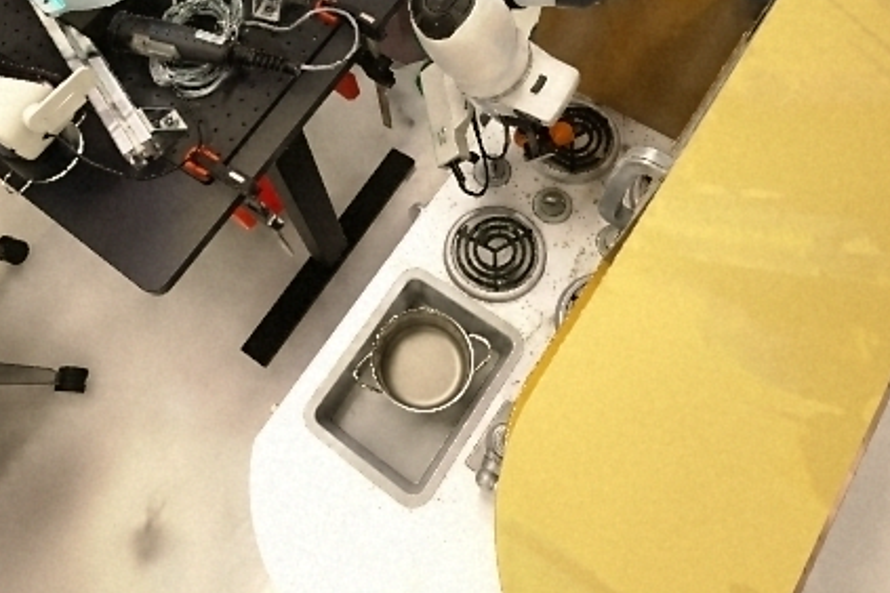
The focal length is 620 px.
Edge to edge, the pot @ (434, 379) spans 13.0 cm.
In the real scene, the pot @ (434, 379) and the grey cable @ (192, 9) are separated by 59.2 cm, point to point.
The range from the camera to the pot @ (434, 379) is 84.3 cm.
